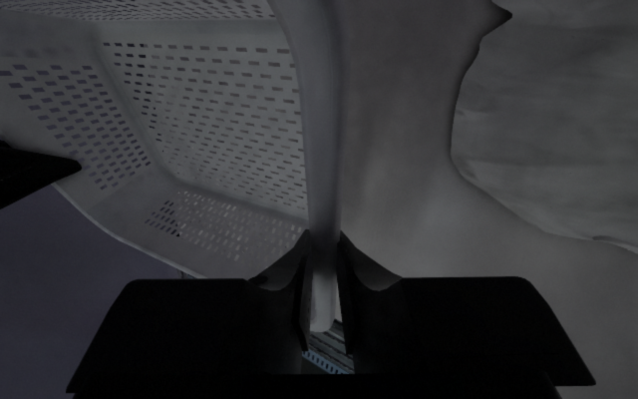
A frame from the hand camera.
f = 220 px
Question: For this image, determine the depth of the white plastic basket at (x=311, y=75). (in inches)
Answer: 2.5 in

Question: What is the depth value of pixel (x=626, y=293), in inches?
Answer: 8.3 in

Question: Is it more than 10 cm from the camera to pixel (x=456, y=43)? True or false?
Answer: True

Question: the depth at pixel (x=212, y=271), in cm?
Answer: 25.2 cm

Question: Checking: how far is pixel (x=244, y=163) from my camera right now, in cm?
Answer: 26.2 cm

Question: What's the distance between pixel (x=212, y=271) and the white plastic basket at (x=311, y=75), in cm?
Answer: 25.2 cm

